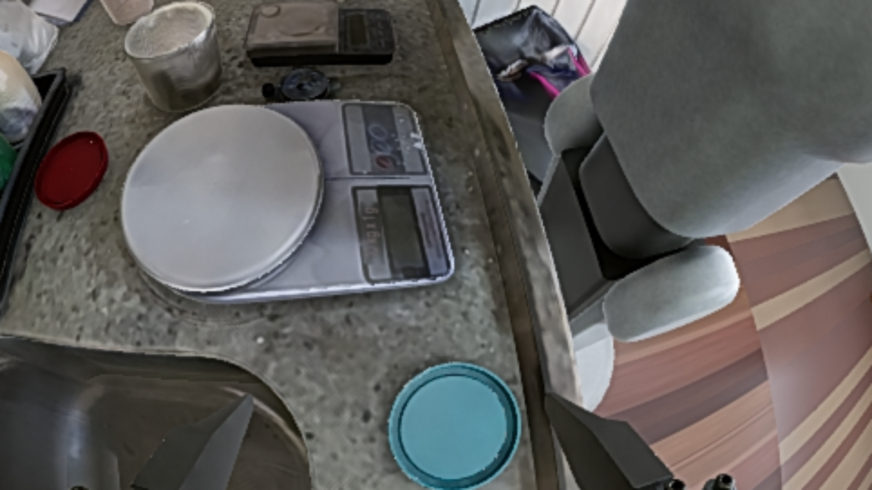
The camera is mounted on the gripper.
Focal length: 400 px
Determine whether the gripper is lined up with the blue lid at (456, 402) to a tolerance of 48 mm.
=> no
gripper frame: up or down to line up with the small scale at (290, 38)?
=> up
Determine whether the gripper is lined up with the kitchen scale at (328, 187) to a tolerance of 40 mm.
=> no
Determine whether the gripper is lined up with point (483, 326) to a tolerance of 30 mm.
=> no
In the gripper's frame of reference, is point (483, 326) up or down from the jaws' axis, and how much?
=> down: 24 mm
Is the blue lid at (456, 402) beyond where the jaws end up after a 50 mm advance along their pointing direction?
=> yes
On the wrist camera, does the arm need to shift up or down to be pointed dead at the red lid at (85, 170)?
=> up
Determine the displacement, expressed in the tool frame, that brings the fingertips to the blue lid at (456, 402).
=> right: 38 mm / down: 61 mm / forward: 81 mm
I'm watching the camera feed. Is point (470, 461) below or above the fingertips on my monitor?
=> below
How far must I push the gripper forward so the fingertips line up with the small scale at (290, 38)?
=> roughly 223 mm
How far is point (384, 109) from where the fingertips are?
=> roughly 234 mm
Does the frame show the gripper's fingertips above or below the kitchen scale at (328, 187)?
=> below
